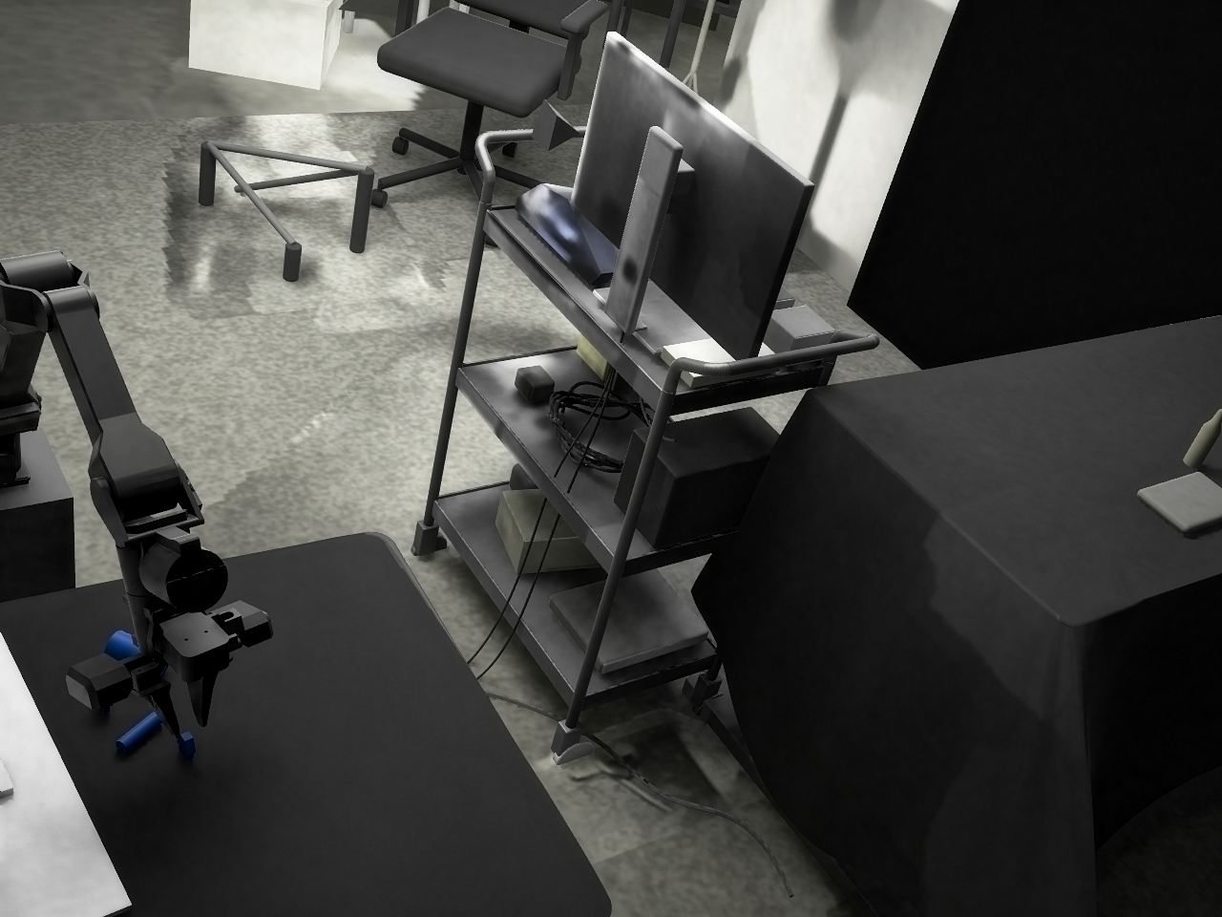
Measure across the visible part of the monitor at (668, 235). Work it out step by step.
Physical size ~ 38.9 cm
Endpoints: (634, 337), (712, 106)
Size in the image = sqrt((712 - 634)**2 + (337 - 106)**2) = 244 px
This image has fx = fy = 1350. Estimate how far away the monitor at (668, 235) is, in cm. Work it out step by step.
Distance = focal length * physical size / size in the image = 1350 * 38.9 / 244 = 215.2 cm
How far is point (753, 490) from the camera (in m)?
2.358
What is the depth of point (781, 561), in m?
2.342
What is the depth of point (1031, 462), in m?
2.218
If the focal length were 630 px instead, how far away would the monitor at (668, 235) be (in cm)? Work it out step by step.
Distance = focal length * physical size / size in the image = 630 * 38.9 / 244 = 100.4 cm
